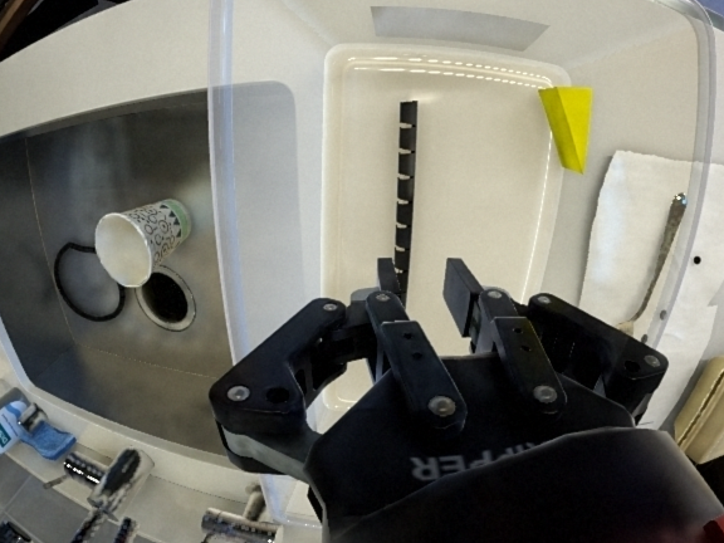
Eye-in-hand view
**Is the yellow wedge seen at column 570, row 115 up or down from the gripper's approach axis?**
up

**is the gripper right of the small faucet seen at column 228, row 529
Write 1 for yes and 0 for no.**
1

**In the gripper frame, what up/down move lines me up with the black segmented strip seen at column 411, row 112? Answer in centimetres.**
up: 7.7

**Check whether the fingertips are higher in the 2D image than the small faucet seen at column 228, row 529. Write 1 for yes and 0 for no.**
1

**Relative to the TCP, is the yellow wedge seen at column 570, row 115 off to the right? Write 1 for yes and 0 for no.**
1

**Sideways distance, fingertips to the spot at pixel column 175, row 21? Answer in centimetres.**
left: 15.8

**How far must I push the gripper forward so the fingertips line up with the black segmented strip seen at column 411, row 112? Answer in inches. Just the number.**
2.2

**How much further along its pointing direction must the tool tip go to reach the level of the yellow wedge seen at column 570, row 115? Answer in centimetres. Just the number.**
2.5

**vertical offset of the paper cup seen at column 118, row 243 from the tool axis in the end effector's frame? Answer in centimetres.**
down: 5.8

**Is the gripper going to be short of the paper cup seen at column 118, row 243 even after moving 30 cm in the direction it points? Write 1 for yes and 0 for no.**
0

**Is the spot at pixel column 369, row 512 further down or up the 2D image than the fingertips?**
down

